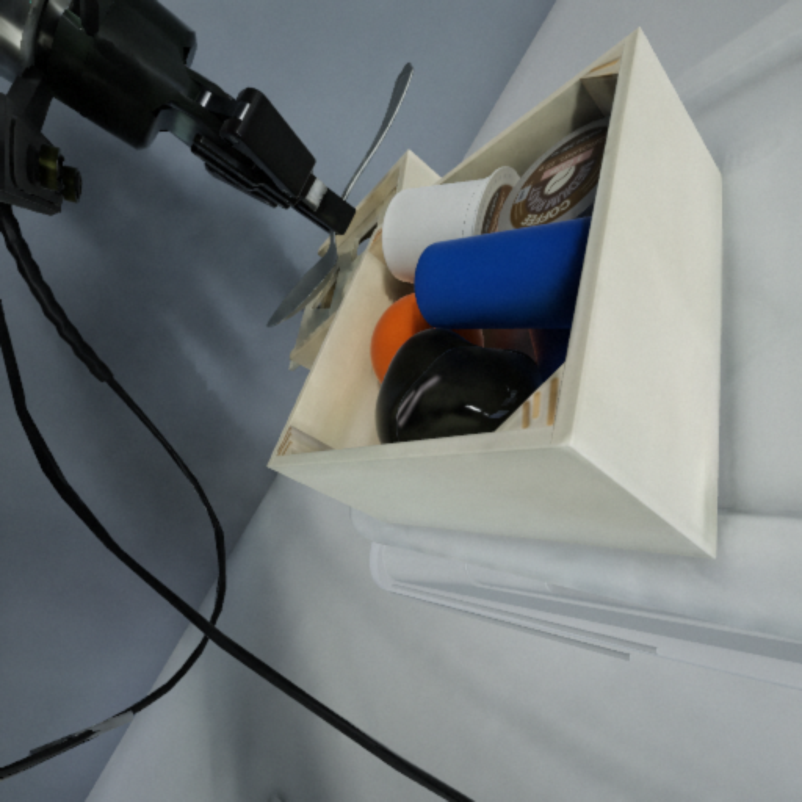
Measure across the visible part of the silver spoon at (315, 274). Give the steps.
Real span: about 6.9 cm
Edges: (285, 320), (336, 244)
Apparent span = sqrt((336 - 285)^2 + (320 - 244)^2) = 92 px
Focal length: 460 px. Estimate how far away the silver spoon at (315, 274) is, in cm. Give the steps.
Depth = focal length * real span / apparent span = 460 * 6.9 / 92 = 34.5 cm
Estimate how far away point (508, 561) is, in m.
0.153
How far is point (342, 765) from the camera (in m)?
0.347
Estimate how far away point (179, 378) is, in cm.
57.8
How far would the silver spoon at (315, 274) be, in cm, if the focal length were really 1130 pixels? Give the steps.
Depth = focal length * real span / apparent span = 1130 * 6.9 / 92 = 84.8 cm
